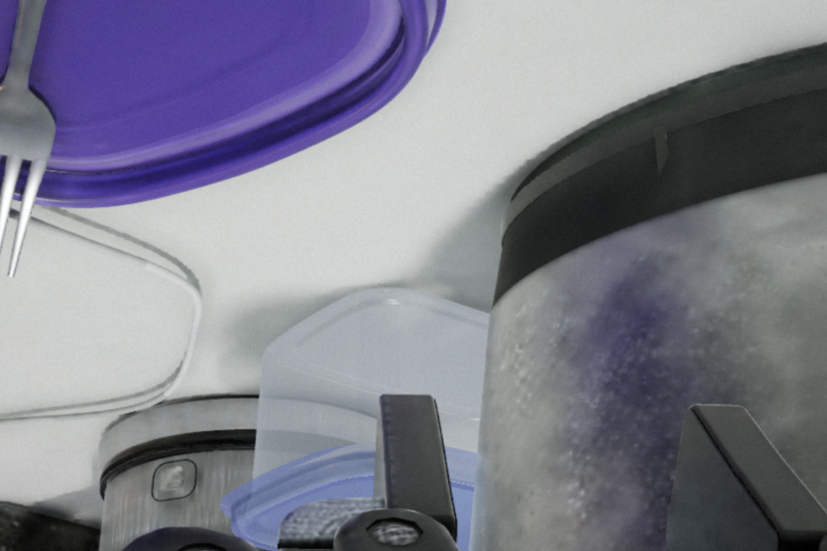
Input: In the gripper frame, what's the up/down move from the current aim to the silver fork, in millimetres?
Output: 9 mm up.
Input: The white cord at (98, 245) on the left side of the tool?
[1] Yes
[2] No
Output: 1
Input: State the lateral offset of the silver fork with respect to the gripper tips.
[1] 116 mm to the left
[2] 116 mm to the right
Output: 1
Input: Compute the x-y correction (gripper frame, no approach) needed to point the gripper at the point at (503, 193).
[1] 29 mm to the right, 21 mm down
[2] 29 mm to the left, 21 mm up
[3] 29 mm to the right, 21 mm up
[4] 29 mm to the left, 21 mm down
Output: 1
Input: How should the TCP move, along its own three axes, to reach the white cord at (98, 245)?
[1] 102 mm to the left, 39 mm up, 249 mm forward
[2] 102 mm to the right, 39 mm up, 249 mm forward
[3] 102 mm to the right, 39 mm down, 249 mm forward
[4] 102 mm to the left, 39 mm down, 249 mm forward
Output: 4
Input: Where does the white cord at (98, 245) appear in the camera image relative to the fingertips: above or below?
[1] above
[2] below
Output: 1
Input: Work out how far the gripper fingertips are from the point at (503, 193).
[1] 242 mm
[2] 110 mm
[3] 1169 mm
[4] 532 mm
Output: 1
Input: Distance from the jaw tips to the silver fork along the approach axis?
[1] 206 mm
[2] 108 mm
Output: 1
